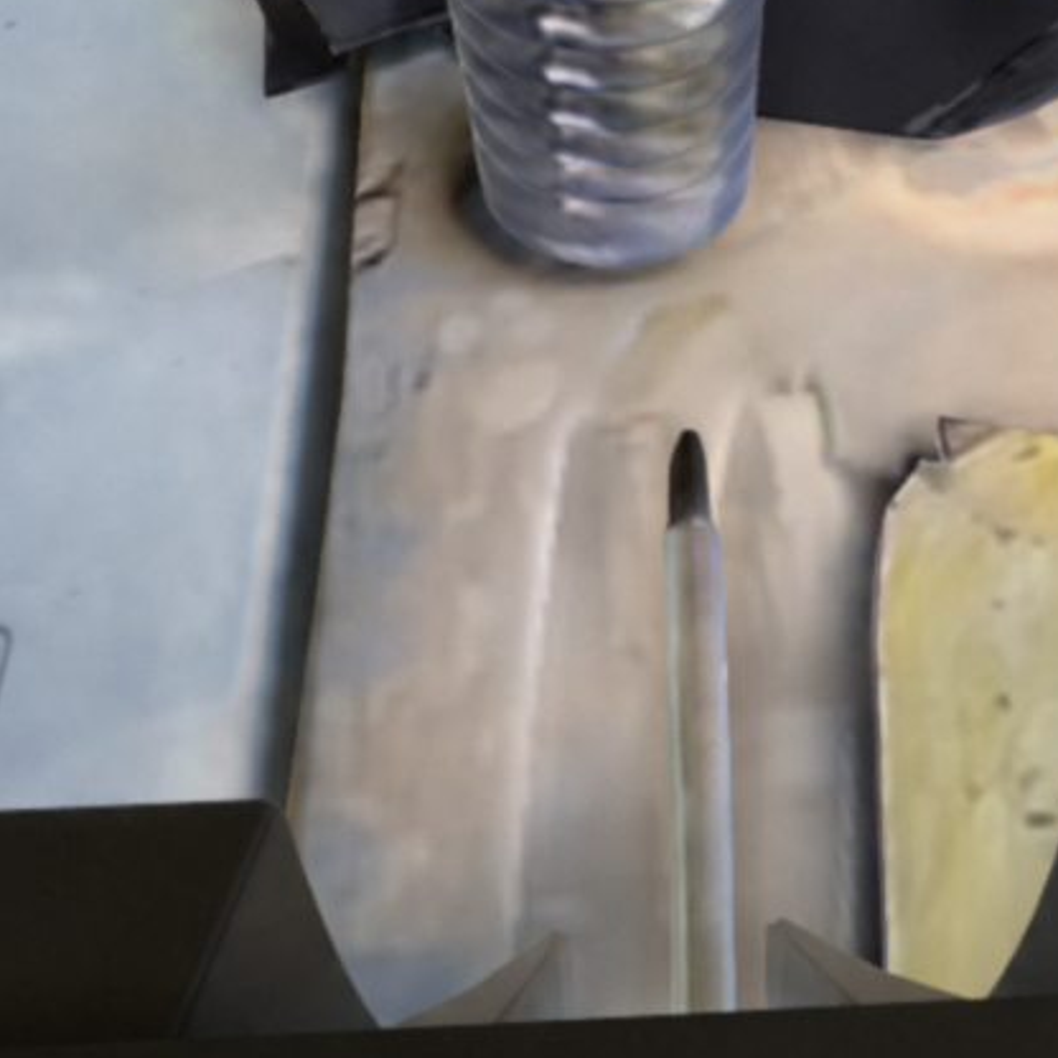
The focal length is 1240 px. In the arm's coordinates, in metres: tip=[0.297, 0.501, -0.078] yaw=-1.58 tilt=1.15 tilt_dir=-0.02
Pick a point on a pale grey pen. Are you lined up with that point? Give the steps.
Pale grey pen: at (698, 904)
Spot straight below the gripper: (669, 1000)
Gap right in the picture ≈ 0.004 m
Gap up in the picture ≈ 0.010 m
Picture right, in the arm's axes = (cos(yaw), sin(yaw)) = (cos(-1.58), sin(-1.58)) = (-0.009, -1.000)
Picture up, in the arm's axes = (-sin(yaw), cos(yaw)) = (1.000, -0.009)
Move = gap right × picture right + gap up × picture up = 0.004 × (-0.009, -1.000) + 0.010 × (1.000, -0.009) = (0.010, -0.004) m
New position = tip + move = (0.297, 0.501) + (0.010, -0.004) = (0.307, 0.497) m
Length of the move = √(0.010² + (-0.004)²) = 0.011 m
Lined up (within 0.02 m)? 0.011 < 0.02, so yes
